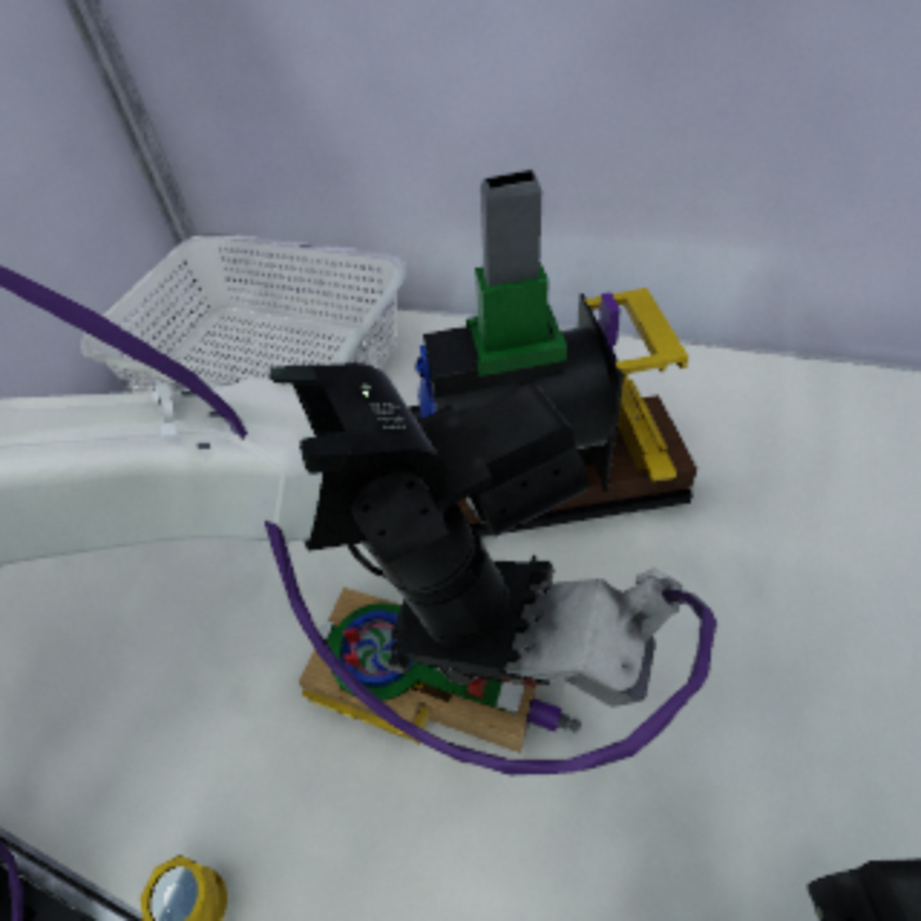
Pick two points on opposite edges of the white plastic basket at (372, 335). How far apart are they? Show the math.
True size ~ 35.5 cm
Opposite edges: (121, 299), (396, 331)
Size in pixels = sqrt((396 - 121)**2 + (331 - 299)**2) = 277 px
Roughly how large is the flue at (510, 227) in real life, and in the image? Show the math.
True size ~ 7.3 cm
Opposite edges: (510, 172), (510, 281)
Size in pixels = 281 - 172 = 109 px
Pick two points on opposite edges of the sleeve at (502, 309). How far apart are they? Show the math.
True size ~ 5.2 cm
Opposite edges: (478, 311), (546, 308)
Size in pixels = sqrt((546 - 478)**2 + (311 - 308)**2) = 68 px
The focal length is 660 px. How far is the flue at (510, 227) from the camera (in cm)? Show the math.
Depth = focal length * true size / size in pixels = 660 * 7.3 / 109 = 44.2 cm
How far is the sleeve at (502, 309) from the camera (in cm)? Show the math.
Depth = focal length * true size / size in pixels = 660 * 5.2 / 68 = 50.5 cm
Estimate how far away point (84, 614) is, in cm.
67.0
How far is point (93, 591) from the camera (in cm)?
68.7
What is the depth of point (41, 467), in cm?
23.2
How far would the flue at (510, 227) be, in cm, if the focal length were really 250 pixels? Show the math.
Depth = focal length * true size / size in pixels = 250 * 7.3 / 109 = 16.7 cm
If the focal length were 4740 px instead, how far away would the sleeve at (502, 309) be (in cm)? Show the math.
Depth = focal length * true size / size in pixels = 4740 * 5.2 / 68 = 362.5 cm
